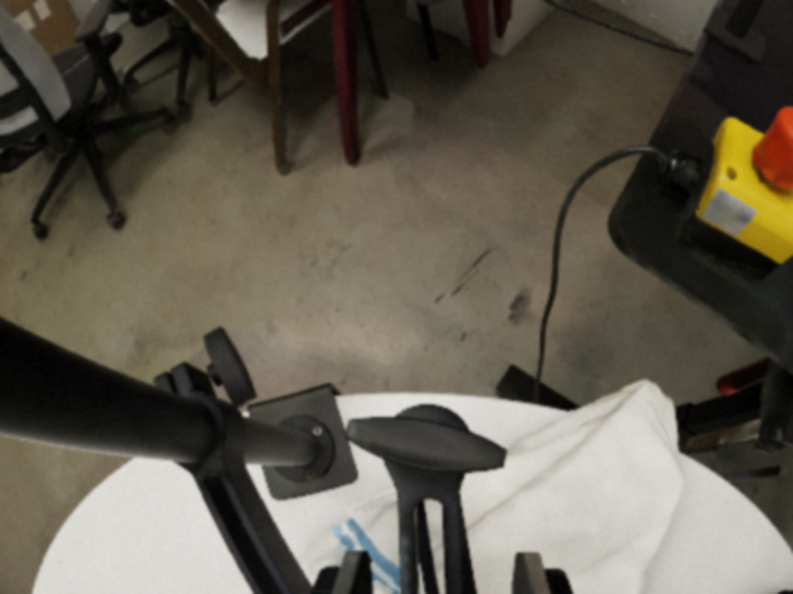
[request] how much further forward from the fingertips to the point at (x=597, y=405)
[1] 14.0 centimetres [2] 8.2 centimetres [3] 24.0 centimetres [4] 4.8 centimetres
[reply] [3] 24.0 centimetres
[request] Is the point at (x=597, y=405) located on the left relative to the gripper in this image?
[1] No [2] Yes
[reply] [1] No
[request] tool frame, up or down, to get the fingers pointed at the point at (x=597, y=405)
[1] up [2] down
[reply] [2] down
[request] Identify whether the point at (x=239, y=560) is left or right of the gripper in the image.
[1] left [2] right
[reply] [1] left
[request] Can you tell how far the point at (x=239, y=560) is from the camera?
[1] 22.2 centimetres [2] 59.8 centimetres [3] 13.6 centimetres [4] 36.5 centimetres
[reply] [3] 13.6 centimetres
